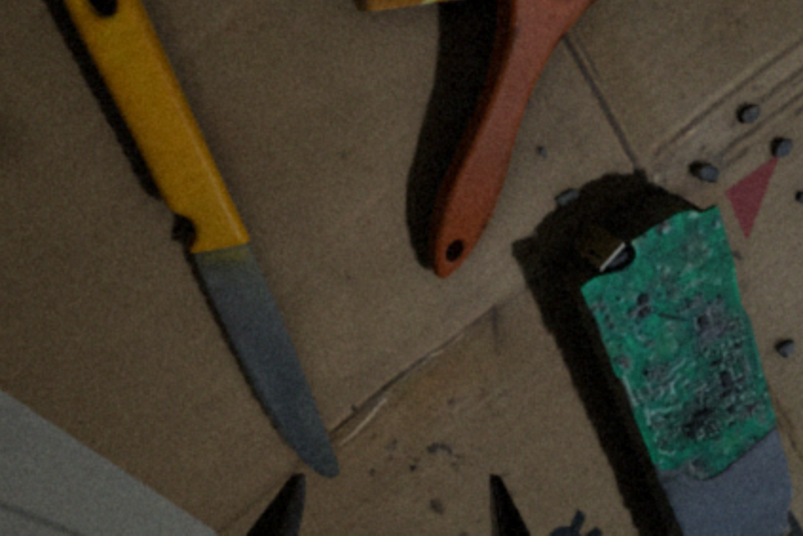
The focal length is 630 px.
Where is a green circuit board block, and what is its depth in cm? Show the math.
Position in the image: (709, 358)
Opposite edges: (613, 394), (759, 352)
Size in pixels = sqrt((759 - 613)**2 + (394 - 352)**2) = 152 px
Physical size ~ 7.2 cm
Distance = focal length * physical size / size in pixels = 630 * 7.2 / 152 = 29.8 cm
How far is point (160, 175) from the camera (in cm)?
21.2
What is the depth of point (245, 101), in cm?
22.2
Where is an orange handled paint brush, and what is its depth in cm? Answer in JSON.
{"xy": [538, 23], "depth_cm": 21.4}
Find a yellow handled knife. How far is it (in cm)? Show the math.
Position in the image: (264, 344)
Opposite edges: (109, 15), (337, 473)
Size in pixels = sqrt((337 - 109)**2 + (473 - 15)**2) = 512 px
Physical size ~ 20.5 cm
Distance = focal length * physical size / size in pixels = 630 * 20.5 / 512 = 25.2 cm
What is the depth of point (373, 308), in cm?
26.9
